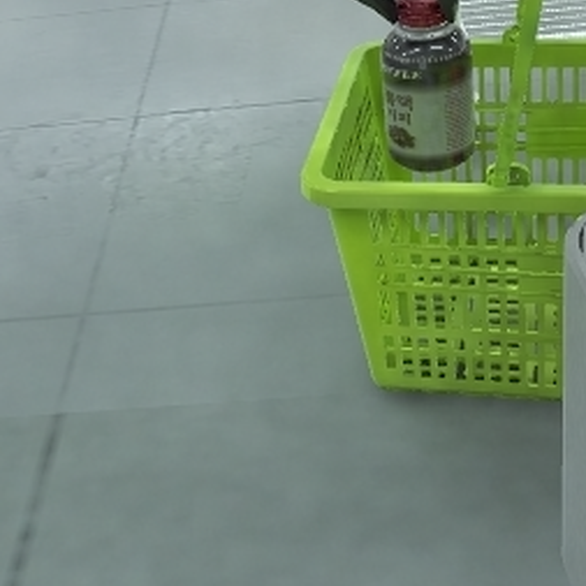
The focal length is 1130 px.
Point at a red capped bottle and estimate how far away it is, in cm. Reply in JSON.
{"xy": [441, 75], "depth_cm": 79.2}
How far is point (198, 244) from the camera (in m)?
1.024
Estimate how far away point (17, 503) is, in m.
0.749
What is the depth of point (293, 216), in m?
1.049
